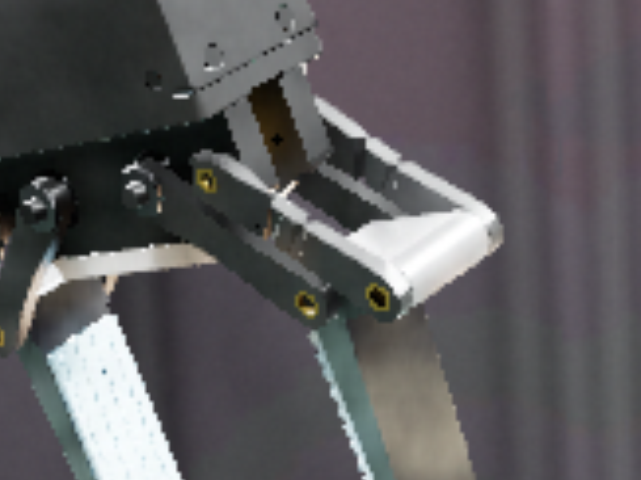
<question>Let me know the depth of pixel <131, 411>.</question>
<answer>The camera is 0.58 m from pixel <131, 411>.</answer>
<question>From the camera, how far is pixel <430, 308>?</question>
<answer>Approximately 2.16 m.</answer>
<question>Distance of pixel <344, 60> relative to pixel <493, 458>?</question>
<answer>~0.38 m</answer>
<question>For this image, determine the depth of pixel <410, 147>.</question>
<answer>I'd estimate 2.13 m.</answer>
<question>I want to know how far pixel <454, 53> is from the camera.</question>
<answer>Around 2.11 m.</answer>
